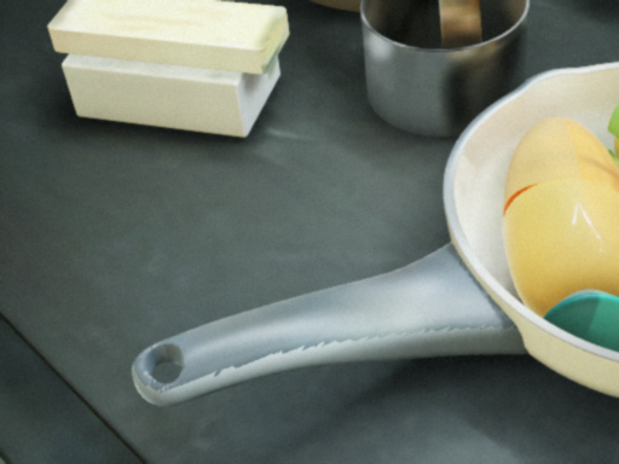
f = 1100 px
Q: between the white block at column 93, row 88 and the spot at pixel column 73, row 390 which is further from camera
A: the white block at column 93, row 88
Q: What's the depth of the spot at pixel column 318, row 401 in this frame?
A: 29.0 cm
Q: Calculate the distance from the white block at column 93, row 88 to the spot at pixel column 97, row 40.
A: 1.8 cm
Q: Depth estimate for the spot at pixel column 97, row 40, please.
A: 36.7 cm
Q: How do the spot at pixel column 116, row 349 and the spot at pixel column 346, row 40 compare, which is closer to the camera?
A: the spot at pixel column 116, row 349
